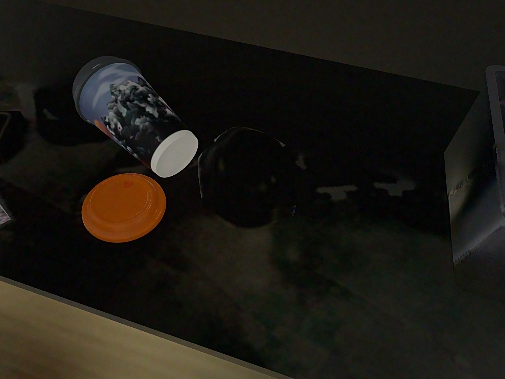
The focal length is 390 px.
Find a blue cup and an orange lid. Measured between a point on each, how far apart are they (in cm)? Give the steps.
Blue cup: pixel (116, 109), depth ≈ 42.4 cm
Orange lid: pixel (144, 202), depth ≈ 41.5 cm
Gap in the image plane ≈ 10.6 cm
Depth gap = 42.4 − 41.5 = 0.9 cm
Straight-line distance = √(gap in the image plane² + depth gap²) = √(10.6² + 0.9²) = 10.6 cm
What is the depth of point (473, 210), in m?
0.366
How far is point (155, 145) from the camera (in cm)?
41.0
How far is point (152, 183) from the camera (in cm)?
44.0
